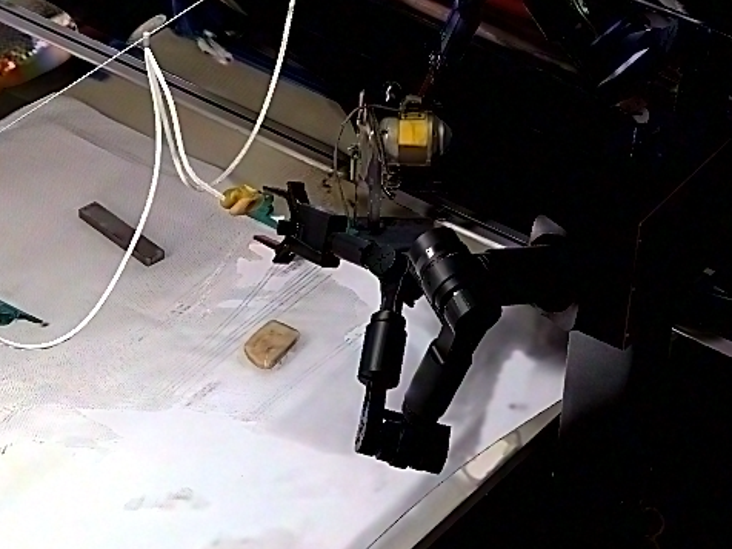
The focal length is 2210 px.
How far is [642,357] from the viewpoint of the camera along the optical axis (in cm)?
385.5

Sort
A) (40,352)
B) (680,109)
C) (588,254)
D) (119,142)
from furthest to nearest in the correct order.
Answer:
(119,142) > (40,352) > (680,109) > (588,254)

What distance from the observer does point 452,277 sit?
3.448m

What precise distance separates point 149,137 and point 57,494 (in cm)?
117.2

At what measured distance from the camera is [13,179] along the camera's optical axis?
15.681 feet

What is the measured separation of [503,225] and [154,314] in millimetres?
788

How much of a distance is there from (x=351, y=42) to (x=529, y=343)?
115.7 cm

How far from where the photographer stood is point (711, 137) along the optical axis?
12.359 ft

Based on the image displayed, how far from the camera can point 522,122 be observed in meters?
4.979

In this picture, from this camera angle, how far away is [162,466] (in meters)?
4.063

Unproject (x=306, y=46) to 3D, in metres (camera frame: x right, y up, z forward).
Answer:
(-0.138, 0.531, 5.157)

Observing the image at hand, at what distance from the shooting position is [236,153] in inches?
192.55

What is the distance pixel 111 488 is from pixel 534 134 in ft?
4.536

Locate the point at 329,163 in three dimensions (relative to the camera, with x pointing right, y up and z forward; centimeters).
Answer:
(-8.0, 24.3, 485.4)

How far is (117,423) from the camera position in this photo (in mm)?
4154

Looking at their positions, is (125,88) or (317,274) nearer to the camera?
(317,274)

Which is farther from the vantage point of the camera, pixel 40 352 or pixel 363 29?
pixel 363 29
